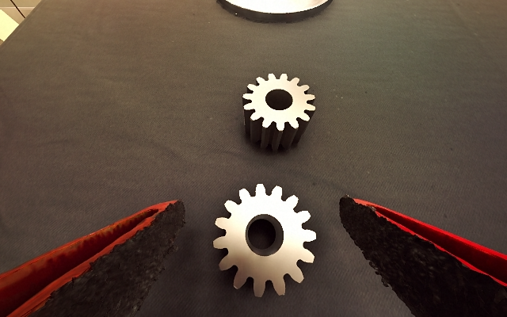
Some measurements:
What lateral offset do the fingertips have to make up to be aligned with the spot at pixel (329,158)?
Right: 46 millimetres
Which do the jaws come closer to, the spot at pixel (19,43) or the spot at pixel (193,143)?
The spot at pixel (193,143)
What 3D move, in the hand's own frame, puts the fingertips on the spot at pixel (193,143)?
Left: 44 millimetres / up: 25 millimetres / forward: 52 millimetres
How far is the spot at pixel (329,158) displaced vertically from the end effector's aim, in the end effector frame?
Up: 16 millimetres
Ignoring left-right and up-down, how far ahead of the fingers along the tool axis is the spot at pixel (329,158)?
46 millimetres
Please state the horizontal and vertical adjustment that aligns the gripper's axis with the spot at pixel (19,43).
Left: 217 millimetres / up: 110 millimetres
